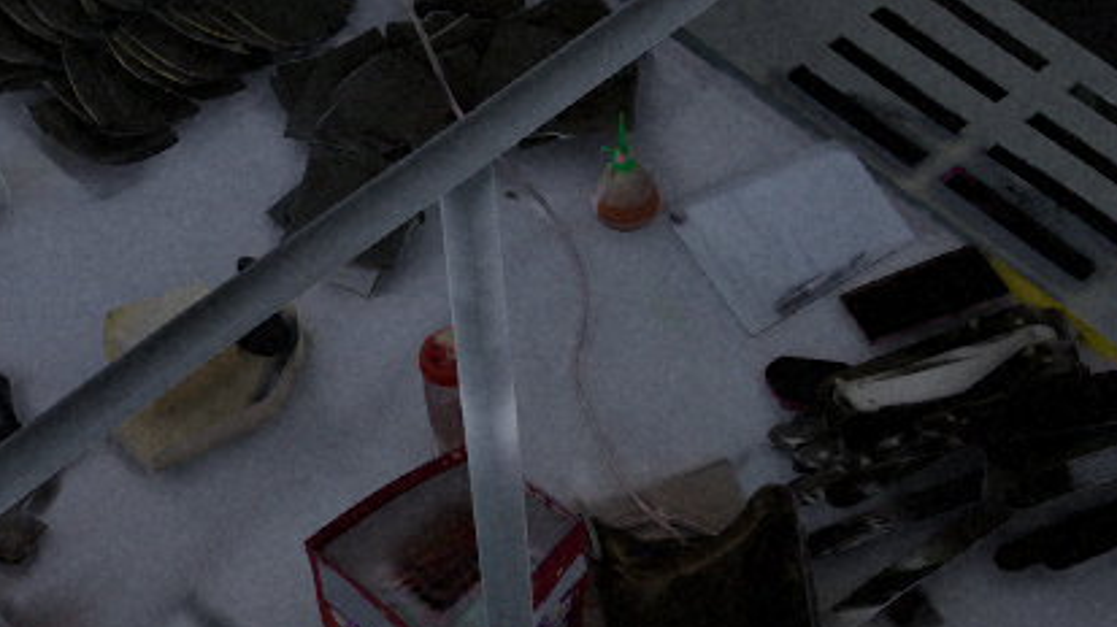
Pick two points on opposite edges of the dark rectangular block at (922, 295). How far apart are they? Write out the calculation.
Real span: about 16.9 cm
Edge pixels: (852, 321), (994, 270)
Apparent span = sqrt((994 - 852)^2 + (321 - 270)^2) = 151 px
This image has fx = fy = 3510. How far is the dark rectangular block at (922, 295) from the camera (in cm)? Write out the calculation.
Depth = focal length * real span / apparent span = 3510 * 16.9 / 151 = 392.8 cm
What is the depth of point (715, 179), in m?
3.88
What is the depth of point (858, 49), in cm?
432.9
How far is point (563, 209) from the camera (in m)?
3.85
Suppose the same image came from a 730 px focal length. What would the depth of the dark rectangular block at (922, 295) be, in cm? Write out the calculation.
Depth = focal length * real span / apparent span = 730 * 16.9 / 151 = 81.7 cm
